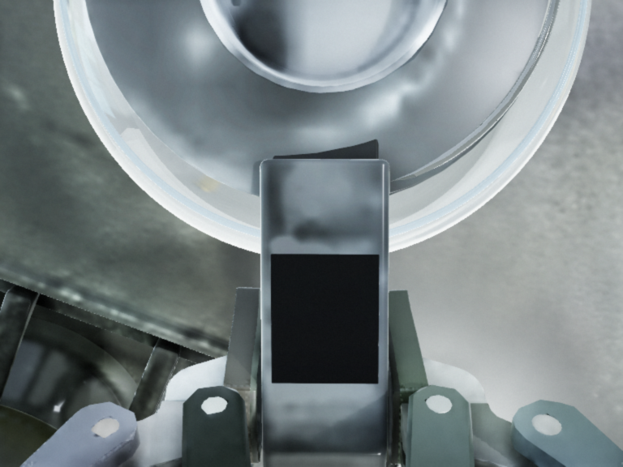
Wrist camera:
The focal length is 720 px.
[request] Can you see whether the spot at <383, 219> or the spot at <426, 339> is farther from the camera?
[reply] the spot at <426, 339>
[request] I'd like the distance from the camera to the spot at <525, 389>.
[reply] around 0.301m
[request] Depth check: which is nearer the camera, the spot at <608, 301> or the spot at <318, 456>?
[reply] the spot at <318, 456>
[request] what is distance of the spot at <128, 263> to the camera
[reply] around 0.278m
